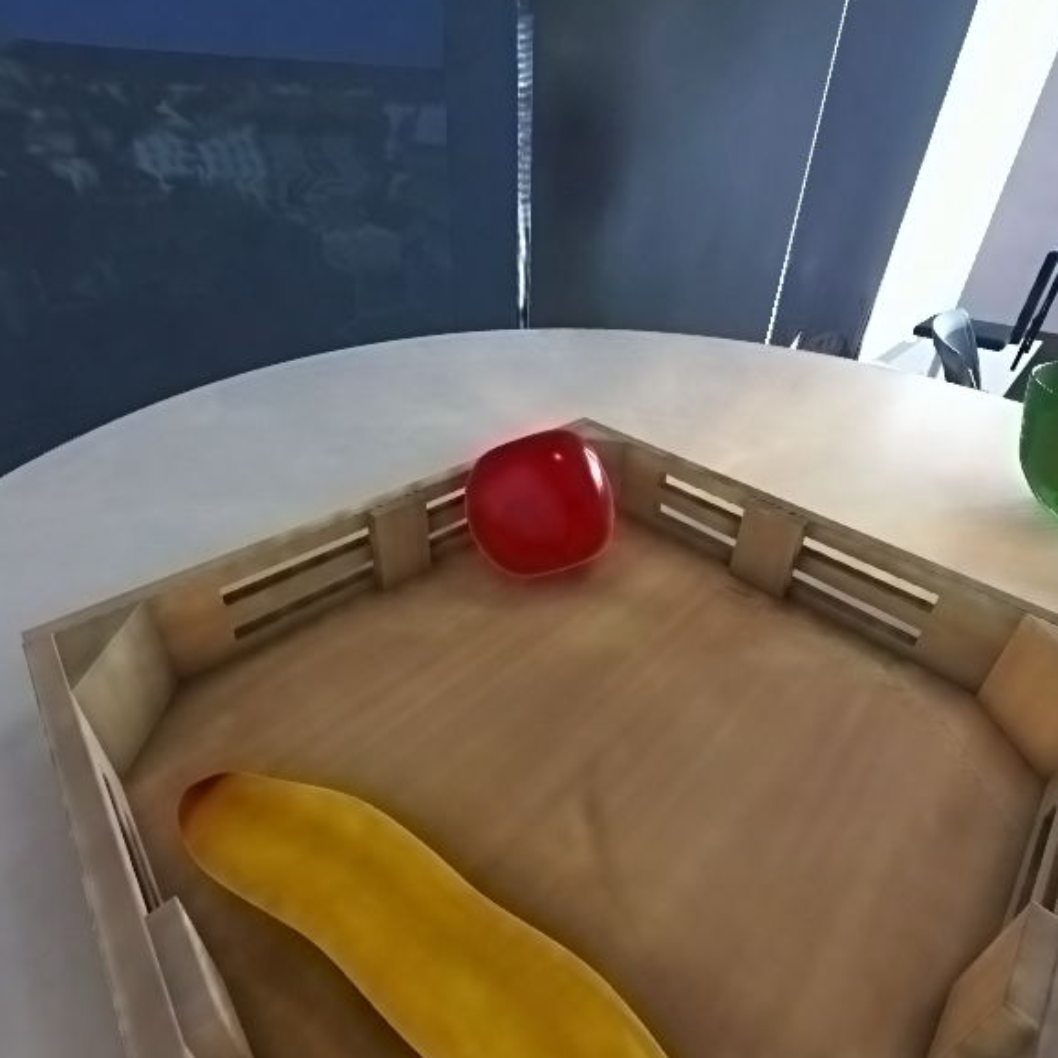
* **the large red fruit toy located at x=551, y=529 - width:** 0.075 m
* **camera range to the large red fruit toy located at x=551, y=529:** 0.275 m
